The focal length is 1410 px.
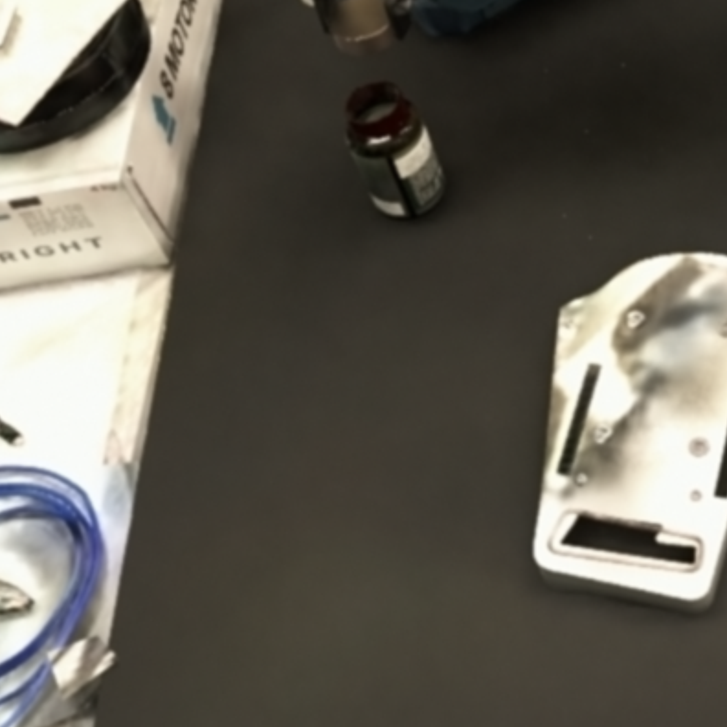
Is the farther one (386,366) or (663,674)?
(386,366)

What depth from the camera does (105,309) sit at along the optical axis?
4.198 ft

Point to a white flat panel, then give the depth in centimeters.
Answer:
(33, 4), 124.2 centimeters

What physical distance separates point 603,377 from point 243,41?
1.914 feet

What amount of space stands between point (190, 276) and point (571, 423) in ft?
1.298

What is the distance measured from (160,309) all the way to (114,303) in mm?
48

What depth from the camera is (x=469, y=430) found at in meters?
1.053

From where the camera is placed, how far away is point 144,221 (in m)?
1.243

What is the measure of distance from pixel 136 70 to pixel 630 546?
0.623 meters

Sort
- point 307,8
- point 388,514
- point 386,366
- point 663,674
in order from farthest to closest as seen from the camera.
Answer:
point 307,8 → point 386,366 → point 388,514 → point 663,674

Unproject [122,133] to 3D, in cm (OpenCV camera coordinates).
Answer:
(-20.8, -19.9, 123.4)

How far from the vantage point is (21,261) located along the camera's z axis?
4.259 ft

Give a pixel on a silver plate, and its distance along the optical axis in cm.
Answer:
(694, 327), 101.6 cm

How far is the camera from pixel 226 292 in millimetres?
1209

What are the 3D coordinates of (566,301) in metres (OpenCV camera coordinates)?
(0.159, -0.048, 1.094)

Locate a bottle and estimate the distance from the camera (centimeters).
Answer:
[382, 144], 112.2 centimeters

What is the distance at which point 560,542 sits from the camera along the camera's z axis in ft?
3.205

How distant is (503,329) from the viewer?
1097 millimetres

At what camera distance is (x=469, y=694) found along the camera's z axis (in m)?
0.935
